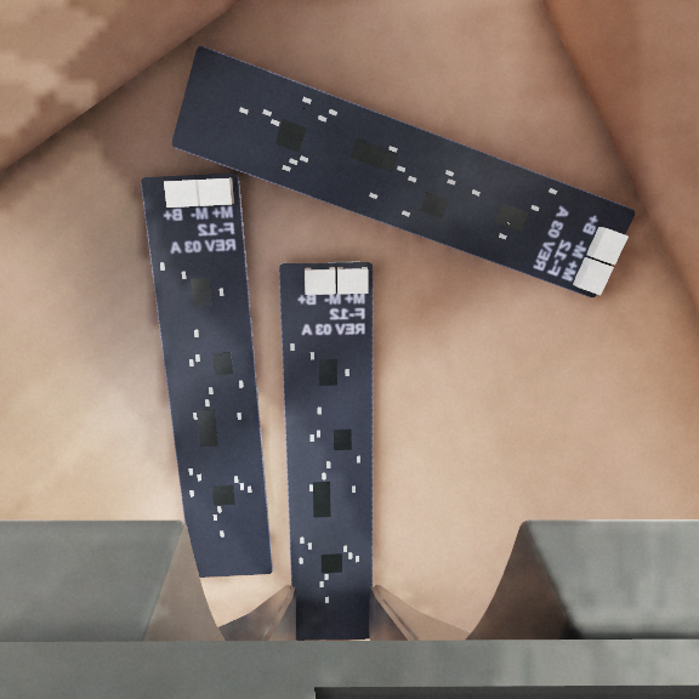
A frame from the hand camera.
Sideways distance, fingertips to the circuit board near <211, 299> in meters? Answer in a sentence.

Lining my fingers up with the circuit board near <211, 299> takes a sideways move of 0.025 metres to the left.

Where does the circuit board near <211, 299> lie vertically with respect to the gripper's line of approach, according to the wrist camera in meters? Answer in a sentence.

In the wrist camera image, the vertical offset of the circuit board near <211, 299> from the gripper's pointing line is 0.073 metres up.

